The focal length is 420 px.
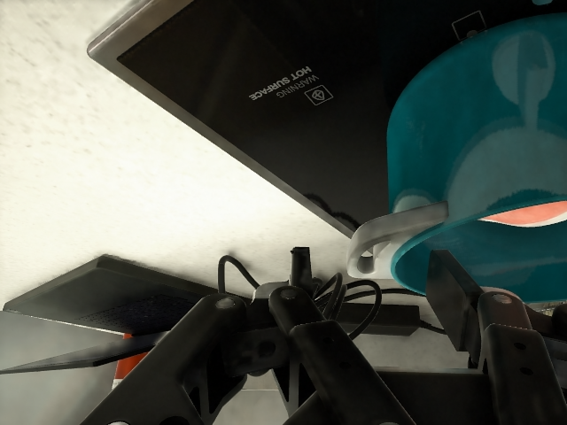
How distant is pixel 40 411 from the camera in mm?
802

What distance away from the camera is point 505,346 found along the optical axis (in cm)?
9.3

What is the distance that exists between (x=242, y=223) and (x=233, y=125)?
13.7cm

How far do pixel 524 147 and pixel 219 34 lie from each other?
120 millimetres

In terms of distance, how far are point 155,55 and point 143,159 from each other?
0.322ft

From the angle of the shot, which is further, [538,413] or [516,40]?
[516,40]

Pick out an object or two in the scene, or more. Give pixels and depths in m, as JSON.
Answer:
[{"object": "black laptop", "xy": [64, 298], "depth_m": 0.558}]

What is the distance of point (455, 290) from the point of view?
13.8cm

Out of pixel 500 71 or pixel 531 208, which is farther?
pixel 531 208

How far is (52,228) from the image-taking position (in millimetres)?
381

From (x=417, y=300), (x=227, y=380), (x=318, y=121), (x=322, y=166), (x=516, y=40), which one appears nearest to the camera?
(x=227, y=380)

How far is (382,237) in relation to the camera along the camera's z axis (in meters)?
0.140

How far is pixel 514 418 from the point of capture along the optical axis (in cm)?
7.3

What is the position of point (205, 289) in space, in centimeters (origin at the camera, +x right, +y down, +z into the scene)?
(-9.4, 9.3, 50.8)

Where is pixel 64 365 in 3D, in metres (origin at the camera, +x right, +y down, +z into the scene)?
(-0.234, 0.163, 0.447)

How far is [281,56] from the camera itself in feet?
0.585

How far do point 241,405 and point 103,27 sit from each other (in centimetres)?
71.3

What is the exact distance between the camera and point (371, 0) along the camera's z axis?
0.153 m
